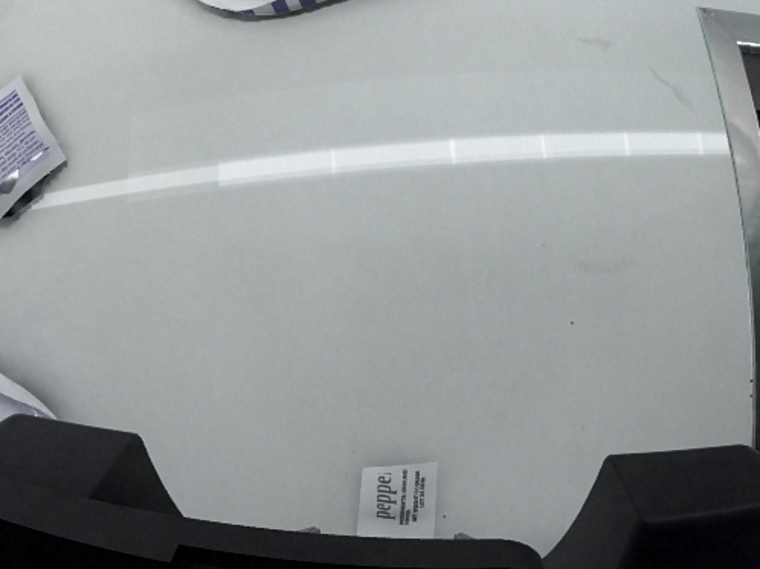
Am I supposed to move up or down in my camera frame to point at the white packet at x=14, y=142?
Up
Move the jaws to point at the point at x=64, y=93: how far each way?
Left 139 mm; up 130 mm
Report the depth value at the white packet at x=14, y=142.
Approximately 179 mm
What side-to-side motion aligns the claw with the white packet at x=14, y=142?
Left 157 mm
